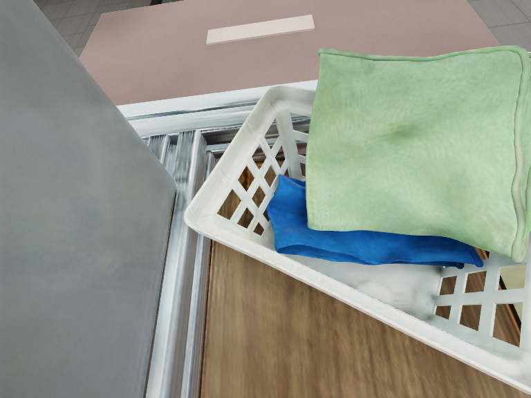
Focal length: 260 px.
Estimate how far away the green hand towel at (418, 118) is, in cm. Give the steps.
Actual size ≈ 8.9 cm
Edges: (418, 56), (418, 235)
Size in pixels = 235 - 56 = 179 px
Depth = focal length × actual size / size in pixels = 260 × 8.9 / 179 = 12.9 cm
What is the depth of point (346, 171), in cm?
14.4
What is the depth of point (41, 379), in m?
0.068
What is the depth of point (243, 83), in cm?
45.8
